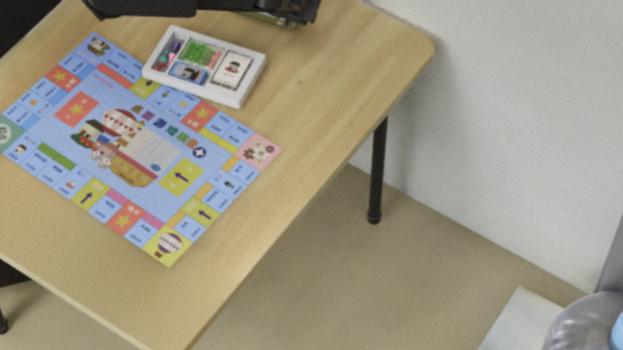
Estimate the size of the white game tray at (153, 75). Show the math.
Actual size ≈ 18.4 cm
Opposite edges: (154, 49), (254, 82)
Size in pixels = √((254 − 154)² + (82 − 49)²) = 105 px
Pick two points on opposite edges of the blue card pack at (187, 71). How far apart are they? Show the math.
Actual size ≈ 6.0 cm
Opposite edges: (172, 67), (206, 78)
Size in pixels = √((206 − 172)² + (78 − 67)²) = 36 px
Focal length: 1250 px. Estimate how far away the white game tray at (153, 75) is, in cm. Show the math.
Depth = focal length × actual size / size in pixels = 1250 × 18.4 / 105 = 219.0 cm
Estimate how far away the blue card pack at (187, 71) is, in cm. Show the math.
Depth = focal length × actual size / size in pixels = 1250 × 6.0 / 36 = 208.3 cm
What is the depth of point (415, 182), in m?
2.543
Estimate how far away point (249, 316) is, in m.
2.448
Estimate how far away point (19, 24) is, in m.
2.511
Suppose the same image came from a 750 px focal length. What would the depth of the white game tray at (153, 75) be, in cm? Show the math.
Depth = focal length × actual size / size in pixels = 750 × 18.4 / 105 = 131.4 cm
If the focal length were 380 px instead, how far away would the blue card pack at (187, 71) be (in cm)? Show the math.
Depth = focal length × actual size / size in pixels = 380 × 6.0 / 36 = 63.3 cm
